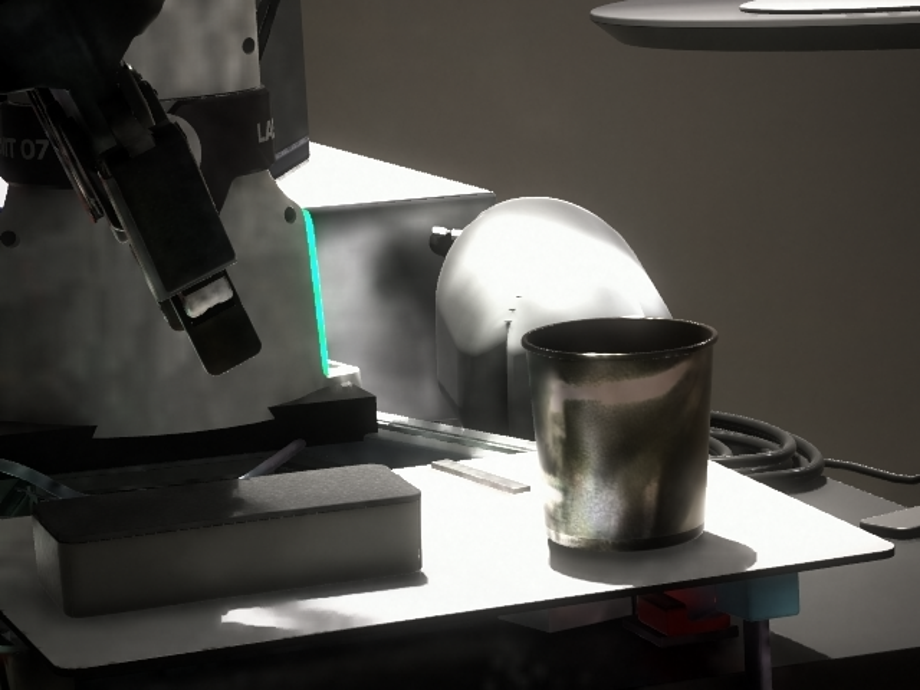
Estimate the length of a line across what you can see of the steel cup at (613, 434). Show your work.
Actual size ≈ 6.1 cm
Endpoints: (534, 434), (709, 434)
Apparent size = 709 - 534 = 175 px
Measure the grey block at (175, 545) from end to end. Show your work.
Actual size ≈ 13.0 cm
Endpoints: (37, 562), (421, 516)
Apparent size = √((421 - 37)² + (562 - 516)²) = 387 px
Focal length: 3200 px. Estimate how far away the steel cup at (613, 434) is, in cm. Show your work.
Distance = focal length × actual size / apparent size = 3200 × 6.1 / 175 = 111.5 cm
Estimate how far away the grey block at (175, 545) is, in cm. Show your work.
Distance = focal length × actual size / apparent size = 3200 × 13.0 / 387 = 107.5 cm
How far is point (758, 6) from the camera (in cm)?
238.6
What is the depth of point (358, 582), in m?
1.087
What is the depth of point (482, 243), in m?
1.572
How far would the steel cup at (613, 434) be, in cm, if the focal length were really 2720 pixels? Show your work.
Distance = focal length × actual size / apparent size = 2720 × 6.1 / 175 = 94.8 cm
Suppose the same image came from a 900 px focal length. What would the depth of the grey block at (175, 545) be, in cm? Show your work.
Distance = focal length × actual size / apparent size = 900 × 13.0 / 387 = 30.2 cm
